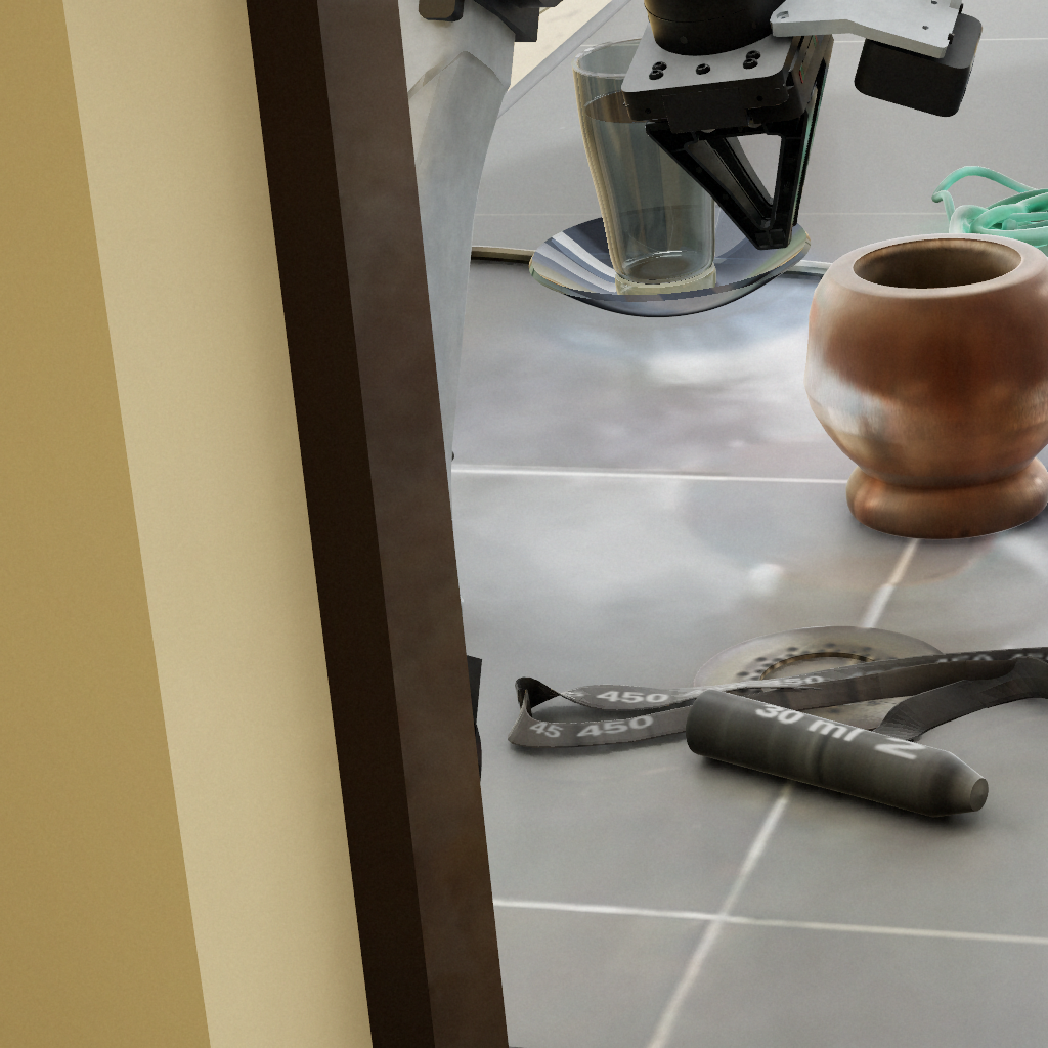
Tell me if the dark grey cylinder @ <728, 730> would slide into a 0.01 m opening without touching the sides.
No.
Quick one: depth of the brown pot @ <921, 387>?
I'd estimate 1.37 m.
